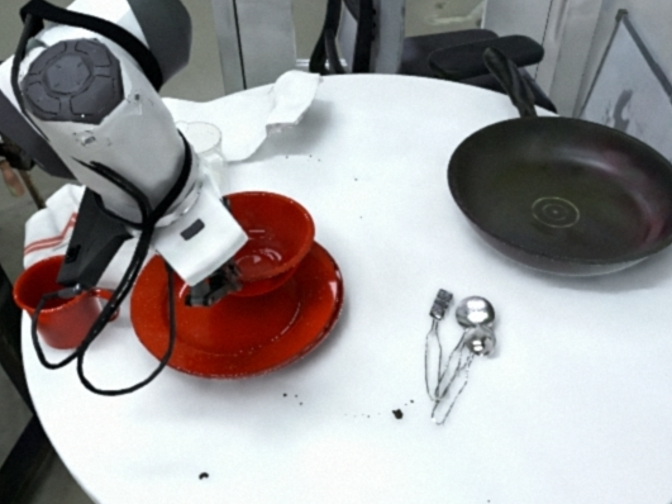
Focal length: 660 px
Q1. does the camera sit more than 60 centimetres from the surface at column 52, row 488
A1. yep

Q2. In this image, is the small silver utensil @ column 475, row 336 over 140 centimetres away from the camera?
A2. nope

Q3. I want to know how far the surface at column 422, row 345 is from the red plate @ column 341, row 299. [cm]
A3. About 11.0 centimetres, straight-line.

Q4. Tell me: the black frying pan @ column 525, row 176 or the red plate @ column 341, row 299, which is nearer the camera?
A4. The red plate is closer.

